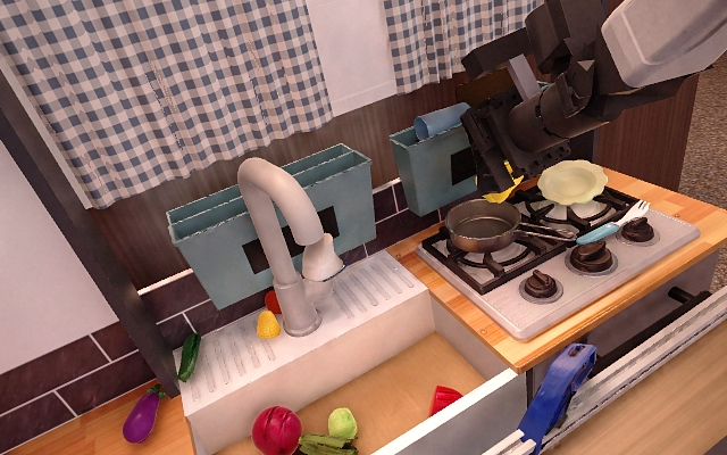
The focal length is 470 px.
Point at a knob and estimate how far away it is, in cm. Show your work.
Pixel: (585, 261)
Edges: (571, 264), (611, 252)
Size in the image = sqrt((611 - 571)^2 + (264 - 252)^2) = 42 px
Real size ≈ 4.7 cm
Distance = focal length * real size / size in the image = 470 * 4.7 / 42 = 52.6 cm
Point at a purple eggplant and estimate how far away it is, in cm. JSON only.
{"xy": [140, 429], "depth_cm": 48.1}
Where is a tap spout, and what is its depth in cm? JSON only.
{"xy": [295, 208], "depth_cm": 39.7}
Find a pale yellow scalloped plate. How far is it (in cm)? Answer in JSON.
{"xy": [573, 180], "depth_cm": 68.3}
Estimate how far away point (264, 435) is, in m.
0.508
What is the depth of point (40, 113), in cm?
43.1
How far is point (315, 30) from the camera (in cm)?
52.0
